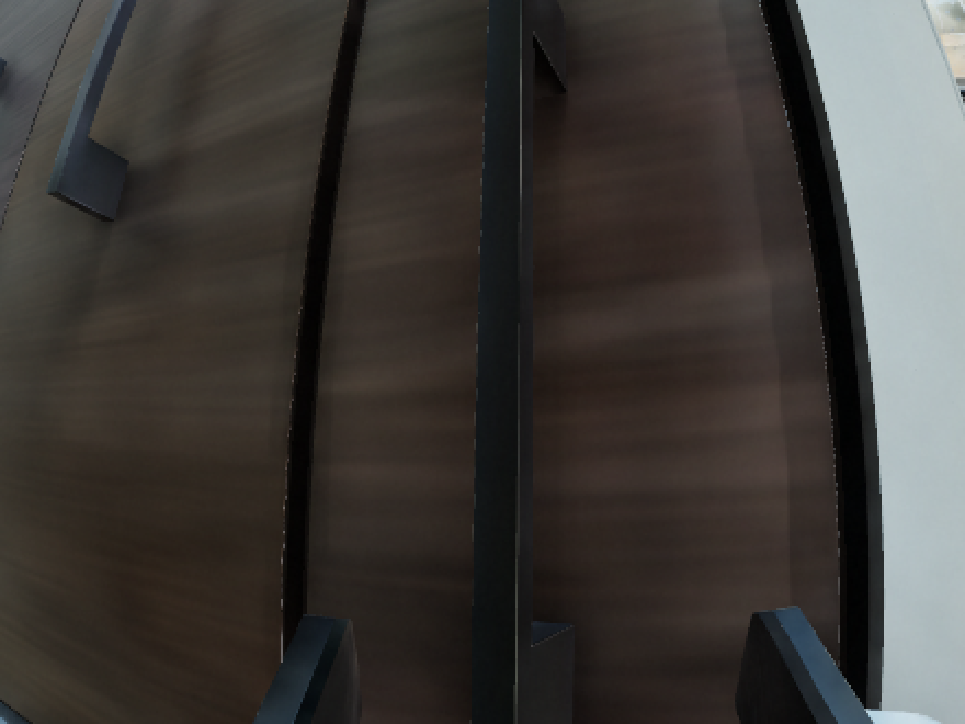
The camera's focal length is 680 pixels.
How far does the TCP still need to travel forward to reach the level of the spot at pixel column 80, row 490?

about 14.2 centimeters

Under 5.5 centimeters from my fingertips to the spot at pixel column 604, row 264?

no

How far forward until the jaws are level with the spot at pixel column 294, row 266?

about 13.8 centimeters

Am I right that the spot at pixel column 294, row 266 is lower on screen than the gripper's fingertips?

no

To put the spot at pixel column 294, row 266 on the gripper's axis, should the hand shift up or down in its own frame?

up

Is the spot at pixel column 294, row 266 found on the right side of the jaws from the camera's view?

no

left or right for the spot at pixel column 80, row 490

left

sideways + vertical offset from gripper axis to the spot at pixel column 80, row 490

left by 19.4 centimeters; down by 5.4 centimeters

